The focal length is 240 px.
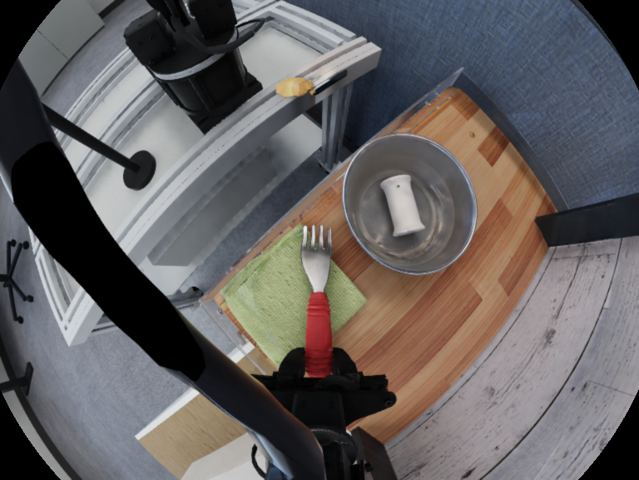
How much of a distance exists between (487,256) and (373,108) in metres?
0.473

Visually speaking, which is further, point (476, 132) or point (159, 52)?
point (476, 132)

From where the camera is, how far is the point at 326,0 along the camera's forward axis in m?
0.324

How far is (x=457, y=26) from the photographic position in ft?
0.689

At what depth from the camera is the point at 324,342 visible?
0.185m

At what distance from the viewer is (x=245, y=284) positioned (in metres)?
0.215

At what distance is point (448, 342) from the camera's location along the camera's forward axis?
21.5cm

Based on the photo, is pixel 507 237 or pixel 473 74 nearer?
pixel 507 237

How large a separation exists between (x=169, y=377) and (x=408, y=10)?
127.1 cm

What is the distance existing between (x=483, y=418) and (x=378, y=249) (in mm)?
193

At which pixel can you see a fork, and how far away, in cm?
[318,300], 19.2 cm

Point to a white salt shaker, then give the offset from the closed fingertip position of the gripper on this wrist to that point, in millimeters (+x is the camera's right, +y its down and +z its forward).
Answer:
(399, 210), offset (70, -129, 8)

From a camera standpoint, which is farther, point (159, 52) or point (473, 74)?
point (473, 74)

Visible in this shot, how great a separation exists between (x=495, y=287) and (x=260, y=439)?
0.951ft

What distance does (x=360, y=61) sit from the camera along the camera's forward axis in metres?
0.261

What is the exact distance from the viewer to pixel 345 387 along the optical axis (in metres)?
0.139

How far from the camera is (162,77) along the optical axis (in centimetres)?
15.6

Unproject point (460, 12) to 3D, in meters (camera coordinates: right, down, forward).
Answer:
(0.193, -0.310, 0.187)

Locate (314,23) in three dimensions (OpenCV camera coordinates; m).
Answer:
(-0.007, -0.343, 0.279)
